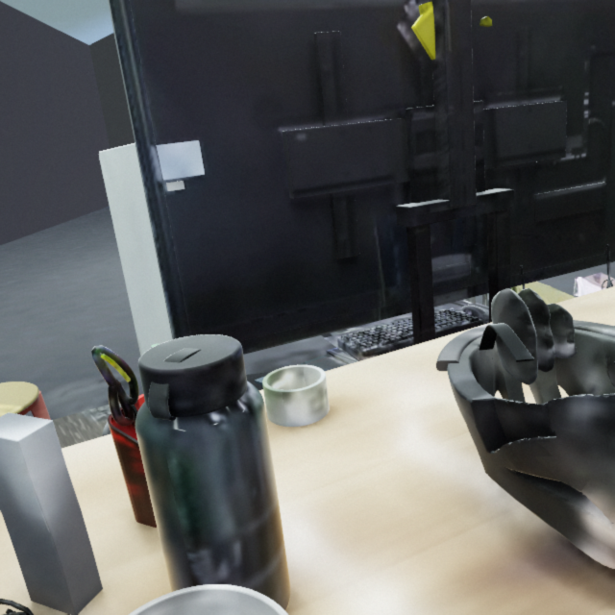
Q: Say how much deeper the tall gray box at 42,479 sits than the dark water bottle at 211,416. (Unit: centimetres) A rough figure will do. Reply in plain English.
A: About 6 centimeters.
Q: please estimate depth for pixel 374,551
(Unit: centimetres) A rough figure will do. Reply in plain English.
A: Maybe 47 centimeters.
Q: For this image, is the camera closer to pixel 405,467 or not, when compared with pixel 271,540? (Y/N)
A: N.
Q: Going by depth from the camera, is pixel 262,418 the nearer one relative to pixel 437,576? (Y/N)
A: Y.
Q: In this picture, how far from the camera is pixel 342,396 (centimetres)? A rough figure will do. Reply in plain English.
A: Maybe 75 centimeters.
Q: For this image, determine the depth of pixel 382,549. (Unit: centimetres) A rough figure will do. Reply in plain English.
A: I'd estimate 47 centimeters.
